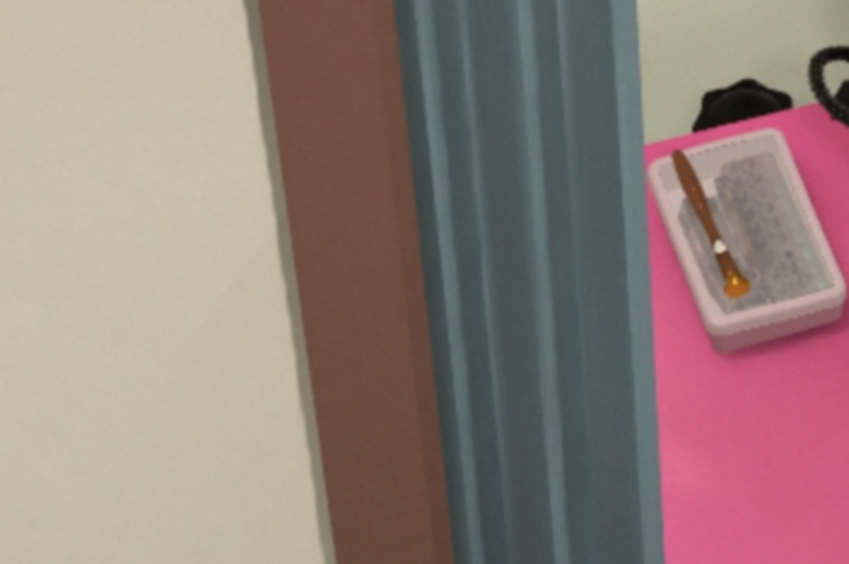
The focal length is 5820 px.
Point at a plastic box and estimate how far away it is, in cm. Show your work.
Pixel: (773, 203)
Opposite edges: (680, 266), (815, 212)
Size in the image = √((815 − 680)² + (266 − 212)²) = 145 px
Physical size ≈ 7.6 cm
Distance from the camera = focal length × physical size ÷ size in the image = 5820 × 7.6 ÷ 145 = 305.0 cm
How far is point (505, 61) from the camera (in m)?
1.69
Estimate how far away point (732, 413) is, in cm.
294.7
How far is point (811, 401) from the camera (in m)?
2.95
